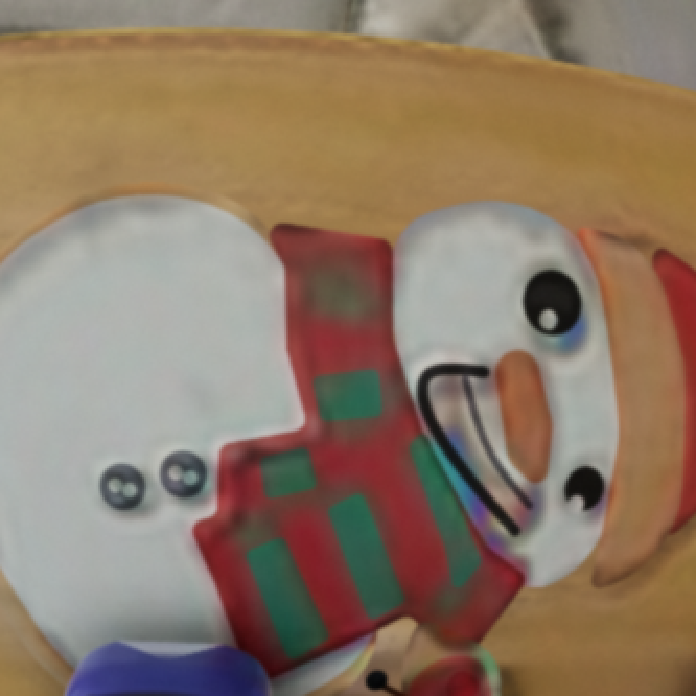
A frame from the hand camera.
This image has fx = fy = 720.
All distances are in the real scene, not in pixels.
The spot at (53,406) lies at a distance from the spot at (237,78) of about 2.4 inches.
The spot at (502,65) lies at a distance from the spot at (492,266) of about 1.4 inches.
The spot at (53,406) is at a depth of 4.4 inches.
